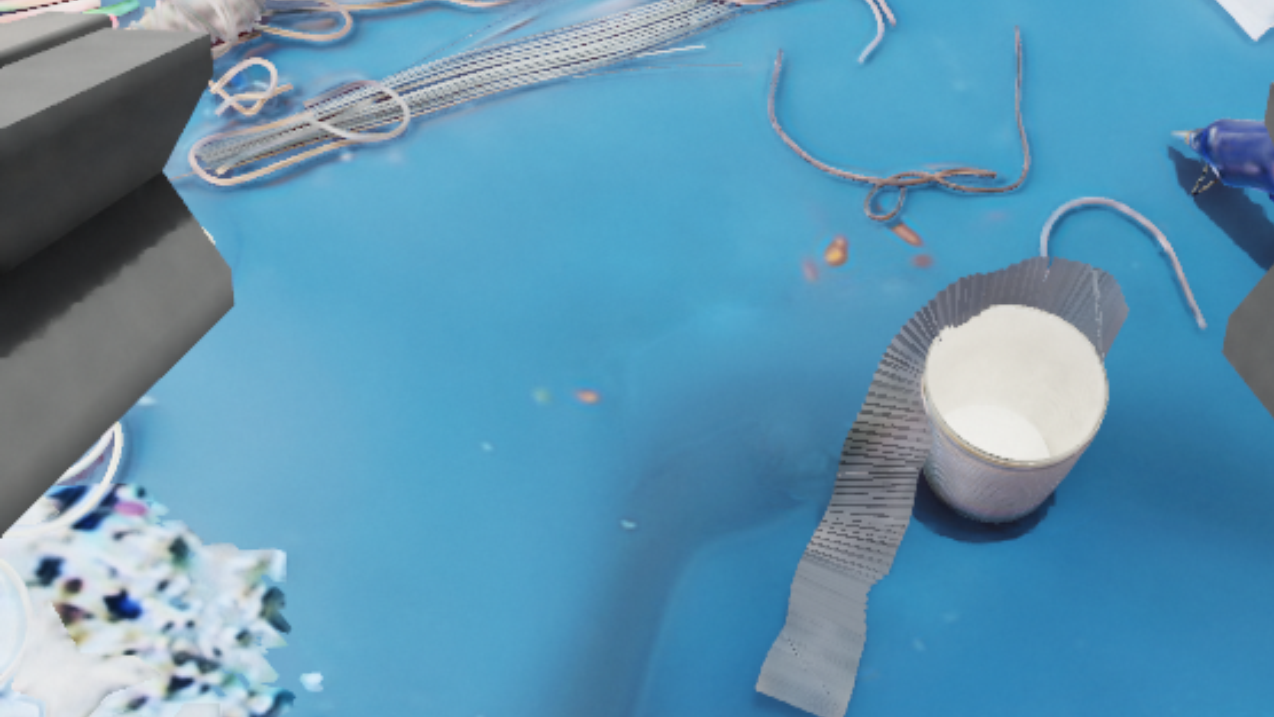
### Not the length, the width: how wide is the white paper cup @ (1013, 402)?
7.0 cm

